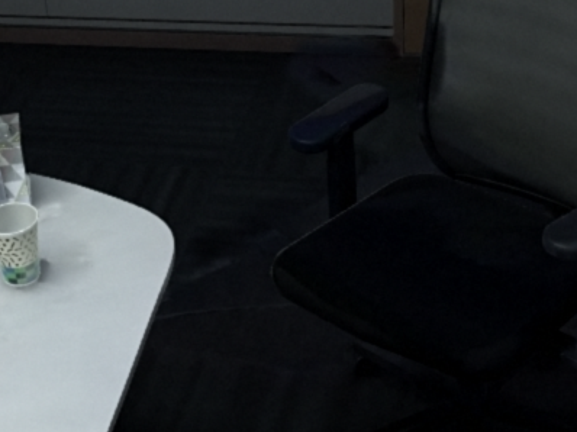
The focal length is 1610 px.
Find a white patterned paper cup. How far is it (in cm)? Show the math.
Pixel: (18, 234)
Opposite edges: (11, 203), (13, 285)
Size in pixels = √((13 - 11)² + (285 - 203)²) = 82 px
Physical size ≈ 13.1 cm
Distance = focal length × physical size / size in pixels = 1610 × 13.1 / 82 = 257.2 cm
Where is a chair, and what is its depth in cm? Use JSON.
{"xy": [431, 277], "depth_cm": 278.4}
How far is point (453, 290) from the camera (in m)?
2.75
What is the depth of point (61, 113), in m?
4.41
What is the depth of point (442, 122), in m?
2.96
